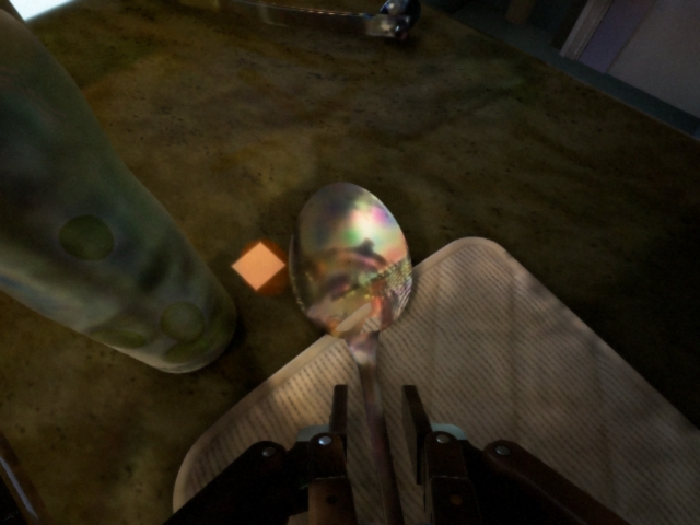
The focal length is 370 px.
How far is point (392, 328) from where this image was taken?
0.657 feet

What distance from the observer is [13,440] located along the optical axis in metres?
0.181

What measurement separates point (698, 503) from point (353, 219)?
210 millimetres

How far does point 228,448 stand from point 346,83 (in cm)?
27.5

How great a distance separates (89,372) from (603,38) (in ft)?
5.542

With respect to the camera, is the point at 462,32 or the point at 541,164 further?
the point at 462,32

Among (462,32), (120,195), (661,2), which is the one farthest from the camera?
(661,2)

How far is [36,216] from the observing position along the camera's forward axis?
0.080 meters

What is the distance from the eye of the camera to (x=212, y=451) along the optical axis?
0.556ft

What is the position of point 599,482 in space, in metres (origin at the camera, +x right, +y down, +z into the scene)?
(0.114, 0.100, 0.168)

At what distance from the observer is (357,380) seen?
0.188 metres

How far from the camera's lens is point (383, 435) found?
172mm

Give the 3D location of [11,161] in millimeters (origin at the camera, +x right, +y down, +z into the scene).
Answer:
(-64, -19, 70)

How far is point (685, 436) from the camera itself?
7.08 inches

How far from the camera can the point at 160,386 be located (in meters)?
0.193

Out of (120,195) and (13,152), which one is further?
(120,195)

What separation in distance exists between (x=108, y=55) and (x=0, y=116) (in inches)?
12.93

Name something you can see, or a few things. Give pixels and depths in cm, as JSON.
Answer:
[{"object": "metal spoon", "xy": [382, 261], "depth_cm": 21.4}]
